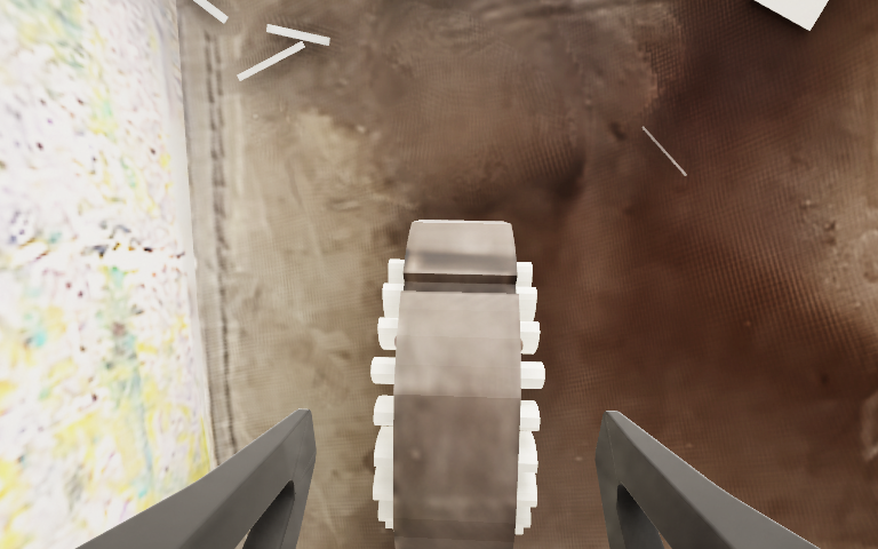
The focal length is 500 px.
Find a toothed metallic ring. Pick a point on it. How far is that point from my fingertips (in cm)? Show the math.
Where the fingertips would meet: pixel (454, 431), depth ≈ 11.1 cm
Toothed metallic ring: pixel (433, 305), depth ≈ 11.0 cm
Ahead = object depth − fingertip depth = 11.0 − 11.1 = -0.1 cm
Right of the fingertips ≈ -0.5 cm
Down from the fingertips ≈ -2.8 cm
Total distance = √(ahead² + right² + down²) = √((-0.1)² + (-0.5)² + (-2.8)²) = 2.8 cm
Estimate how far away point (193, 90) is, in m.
0.194
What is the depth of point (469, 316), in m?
0.109
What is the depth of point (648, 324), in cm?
19.9
